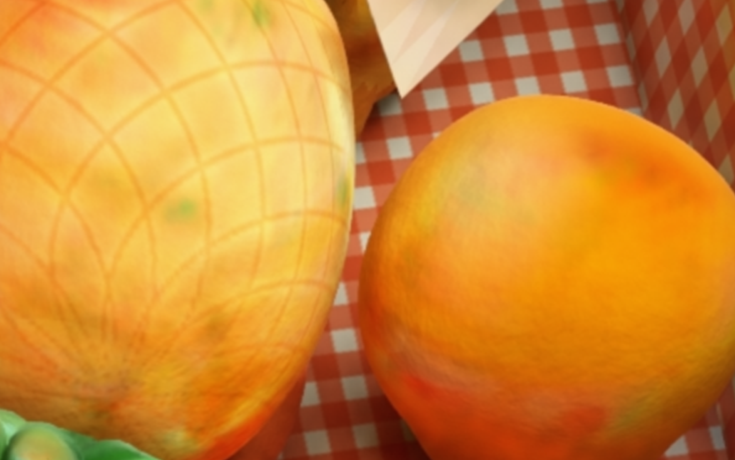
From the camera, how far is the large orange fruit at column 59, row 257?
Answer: Estimated at 58 centimeters.
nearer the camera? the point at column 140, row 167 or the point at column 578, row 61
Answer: The point at column 140, row 167 is closest.
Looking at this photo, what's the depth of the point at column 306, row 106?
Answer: Its depth is about 61 centimeters.
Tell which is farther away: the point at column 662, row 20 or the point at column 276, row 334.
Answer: The point at column 662, row 20 lies farther out.
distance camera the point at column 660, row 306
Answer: Close to 60 centimeters.
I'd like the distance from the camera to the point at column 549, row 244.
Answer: Around 60 centimeters.
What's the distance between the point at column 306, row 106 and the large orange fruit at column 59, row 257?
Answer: Around 5 centimeters, point to point.
